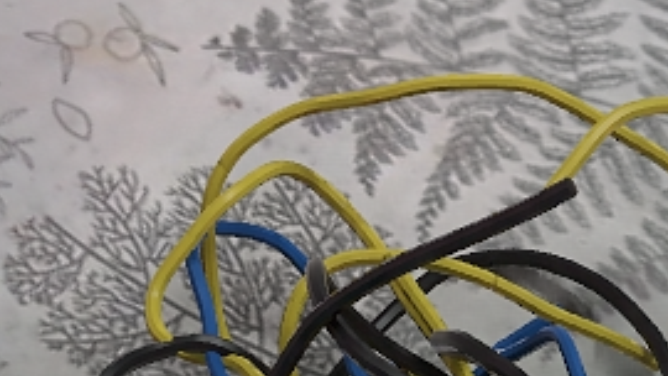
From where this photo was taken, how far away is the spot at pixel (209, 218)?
85.5 centimeters
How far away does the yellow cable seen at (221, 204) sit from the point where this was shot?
85.6 centimeters
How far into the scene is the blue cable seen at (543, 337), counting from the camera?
84.3 centimeters
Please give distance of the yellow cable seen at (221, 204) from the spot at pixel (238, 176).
3.9 centimeters
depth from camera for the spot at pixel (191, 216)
89.0 centimeters
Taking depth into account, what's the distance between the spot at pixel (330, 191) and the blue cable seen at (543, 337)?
5.1 centimeters
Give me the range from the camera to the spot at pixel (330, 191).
87.1 centimeters
